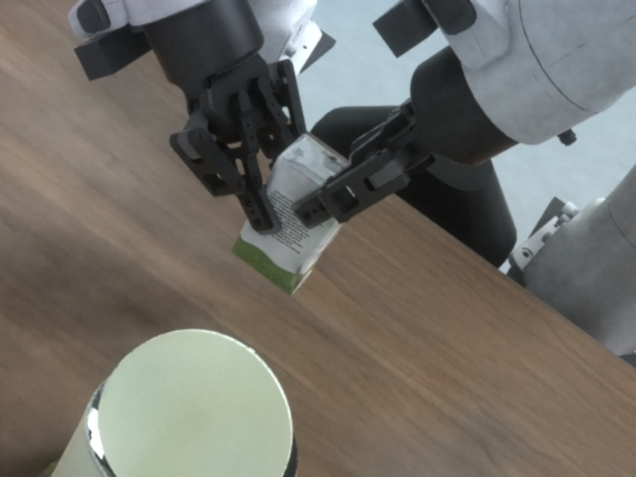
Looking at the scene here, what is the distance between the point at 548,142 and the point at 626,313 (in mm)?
1596

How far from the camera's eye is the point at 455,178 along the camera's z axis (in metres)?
1.11

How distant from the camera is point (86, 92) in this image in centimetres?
93.2

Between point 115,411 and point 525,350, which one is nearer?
point 115,411

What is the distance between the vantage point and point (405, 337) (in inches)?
35.04

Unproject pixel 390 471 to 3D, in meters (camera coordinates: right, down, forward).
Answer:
(0.057, 0.182, 0.791)

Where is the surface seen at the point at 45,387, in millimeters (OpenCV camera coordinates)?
(-194, 106, 722)

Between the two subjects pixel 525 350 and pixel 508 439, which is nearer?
pixel 508 439

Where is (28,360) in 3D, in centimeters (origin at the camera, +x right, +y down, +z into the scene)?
(-20.8, 8.8, 73.0)

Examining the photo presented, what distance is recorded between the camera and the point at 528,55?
559 mm

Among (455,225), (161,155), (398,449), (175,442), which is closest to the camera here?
(175,442)

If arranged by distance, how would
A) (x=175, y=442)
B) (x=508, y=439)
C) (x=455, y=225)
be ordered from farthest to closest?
(x=455, y=225) > (x=508, y=439) > (x=175, y=442)

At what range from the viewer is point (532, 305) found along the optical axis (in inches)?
38.71

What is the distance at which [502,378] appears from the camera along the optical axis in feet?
2.97

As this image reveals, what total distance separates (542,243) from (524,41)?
624 millimetres

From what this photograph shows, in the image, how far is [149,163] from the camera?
905 millimetres

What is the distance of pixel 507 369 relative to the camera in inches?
35.96

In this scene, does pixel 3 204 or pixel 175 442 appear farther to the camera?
pixel 3 204

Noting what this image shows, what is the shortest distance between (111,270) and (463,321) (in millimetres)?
326

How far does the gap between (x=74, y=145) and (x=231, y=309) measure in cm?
20.4

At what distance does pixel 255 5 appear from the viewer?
1064 millimetres

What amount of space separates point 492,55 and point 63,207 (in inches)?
16.22

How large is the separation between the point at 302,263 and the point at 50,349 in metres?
0.20
